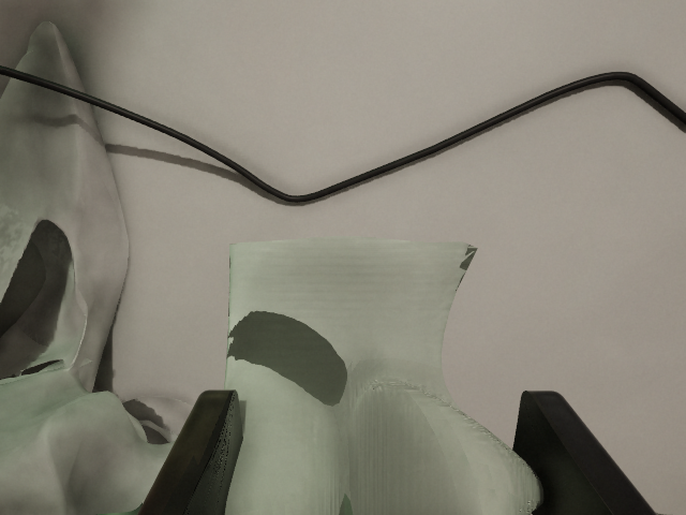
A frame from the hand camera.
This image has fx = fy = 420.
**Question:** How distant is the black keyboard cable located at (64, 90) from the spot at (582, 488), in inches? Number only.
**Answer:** 9.2

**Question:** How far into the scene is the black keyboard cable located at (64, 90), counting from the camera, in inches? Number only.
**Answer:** 7.5

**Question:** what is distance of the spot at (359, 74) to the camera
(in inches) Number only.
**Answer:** 8.2

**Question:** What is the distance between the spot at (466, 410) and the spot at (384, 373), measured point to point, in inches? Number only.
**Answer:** 7.1

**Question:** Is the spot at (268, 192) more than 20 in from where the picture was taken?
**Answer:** No.

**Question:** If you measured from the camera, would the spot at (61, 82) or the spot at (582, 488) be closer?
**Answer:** spot at (582, 488)

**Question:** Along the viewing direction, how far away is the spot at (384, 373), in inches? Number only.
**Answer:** 4.2

